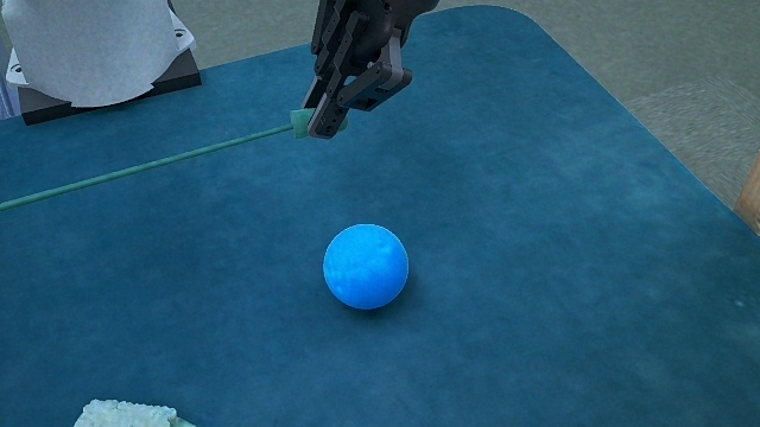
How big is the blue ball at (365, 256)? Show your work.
Physical size ≈ 6.2 cm
Opposite edges: (365, 224), (365, 309)
Apparent size = 309 − 224 = 85 px
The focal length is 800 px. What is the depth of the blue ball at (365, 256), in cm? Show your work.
Depth = focal length × physical size ÷ apparent size = 800 × 6.2 ÷ 85 = 58.4 cm
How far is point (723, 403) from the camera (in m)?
0.55
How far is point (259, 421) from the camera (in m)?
0.54
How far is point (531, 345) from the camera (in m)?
0.58
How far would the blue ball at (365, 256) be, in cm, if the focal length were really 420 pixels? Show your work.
Depth = focal length × physical size ÷ apparent size = 420 × 6.2 ÷ 85 = 30.6 cm
